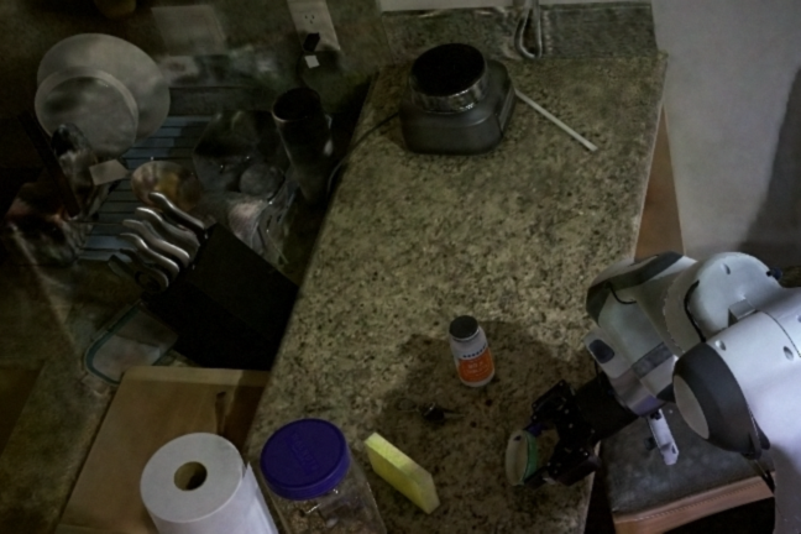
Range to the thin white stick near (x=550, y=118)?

2.68 m

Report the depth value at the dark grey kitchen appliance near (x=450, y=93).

2.61 m

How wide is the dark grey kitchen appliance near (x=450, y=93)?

0.19 m

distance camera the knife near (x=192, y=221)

2.52 m

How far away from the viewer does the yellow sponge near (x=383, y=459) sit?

2.21 m

